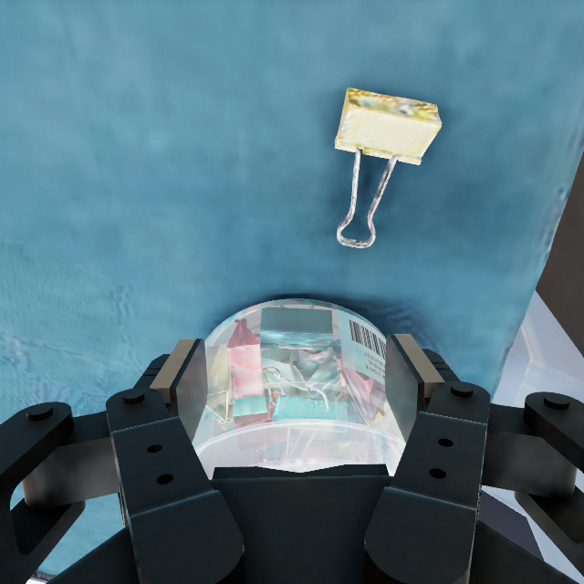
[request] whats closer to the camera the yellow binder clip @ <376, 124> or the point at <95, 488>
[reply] The point at <95, 488>, it seems.
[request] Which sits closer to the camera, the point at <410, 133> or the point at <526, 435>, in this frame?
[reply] The point at <526, 435> is nearer the lens.
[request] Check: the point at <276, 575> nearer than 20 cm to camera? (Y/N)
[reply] Y
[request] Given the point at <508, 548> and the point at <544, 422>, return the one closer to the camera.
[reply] the point at <508, 548>
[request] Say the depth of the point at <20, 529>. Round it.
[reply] Looks like 10 cm.
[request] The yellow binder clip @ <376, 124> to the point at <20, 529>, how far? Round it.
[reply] The distance is about 15 cm.
